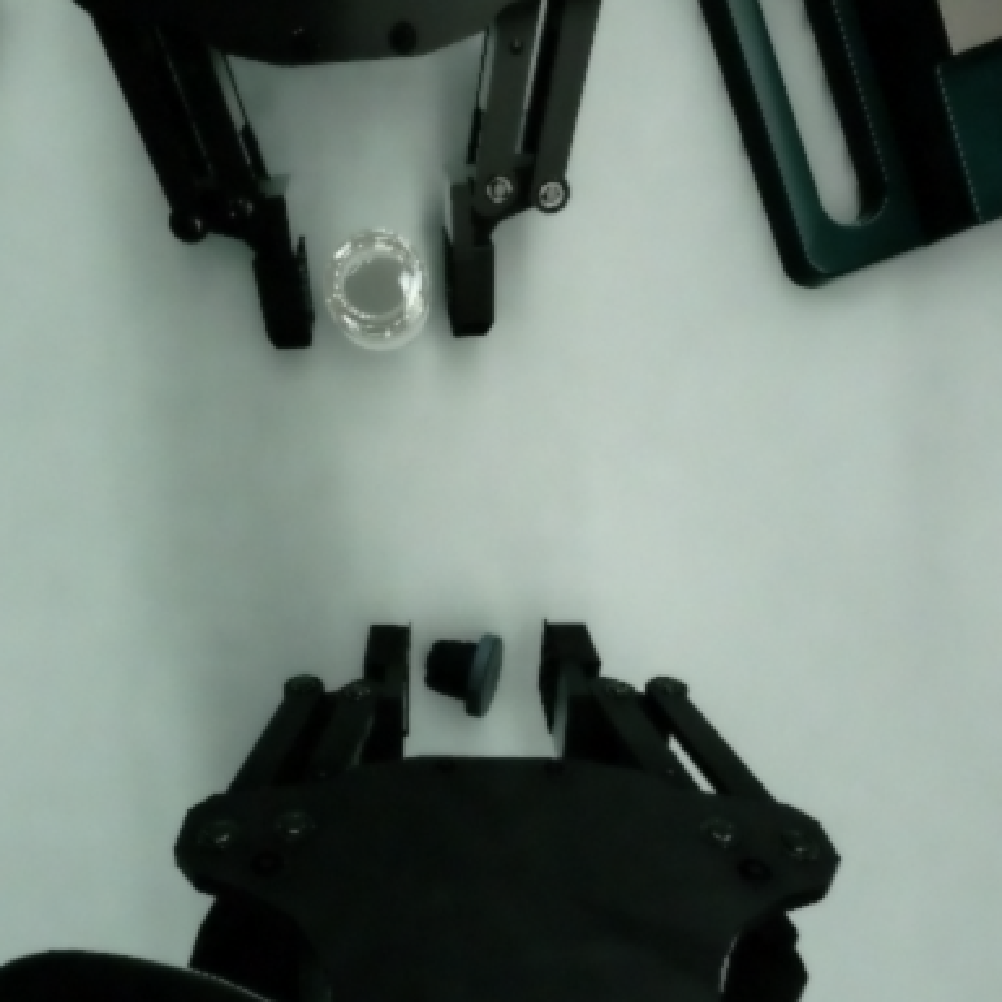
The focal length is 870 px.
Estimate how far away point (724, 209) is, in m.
0.193
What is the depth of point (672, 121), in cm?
19.1
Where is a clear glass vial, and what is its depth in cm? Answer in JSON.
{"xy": [365, 300], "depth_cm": 19.4}
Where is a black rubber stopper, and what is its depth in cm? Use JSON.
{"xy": [451, 675], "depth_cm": 19.2}
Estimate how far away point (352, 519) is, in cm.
20.1
